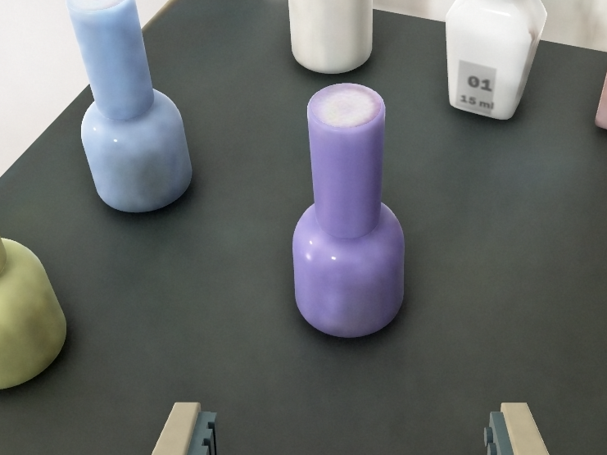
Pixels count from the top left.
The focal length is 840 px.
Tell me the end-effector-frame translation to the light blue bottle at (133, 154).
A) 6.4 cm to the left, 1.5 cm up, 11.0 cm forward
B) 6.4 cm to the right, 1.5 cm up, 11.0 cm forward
A
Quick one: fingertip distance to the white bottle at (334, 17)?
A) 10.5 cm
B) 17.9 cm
B
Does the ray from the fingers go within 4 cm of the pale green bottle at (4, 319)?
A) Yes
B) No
B
